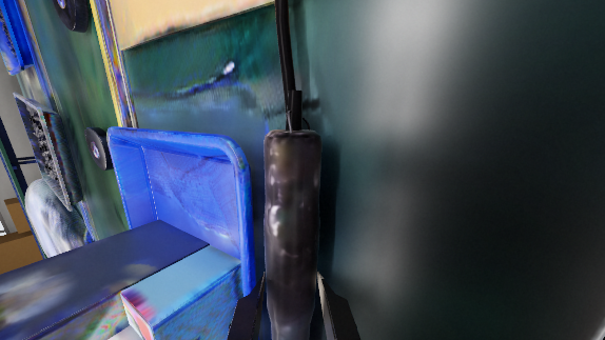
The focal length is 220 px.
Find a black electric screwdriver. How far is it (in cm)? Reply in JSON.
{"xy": [296, 222], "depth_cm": 12.3}
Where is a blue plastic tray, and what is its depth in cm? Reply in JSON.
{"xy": [180, 179], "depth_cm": 25.1}
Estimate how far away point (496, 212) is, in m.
0.097
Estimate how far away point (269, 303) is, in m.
0.155
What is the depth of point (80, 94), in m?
0.388
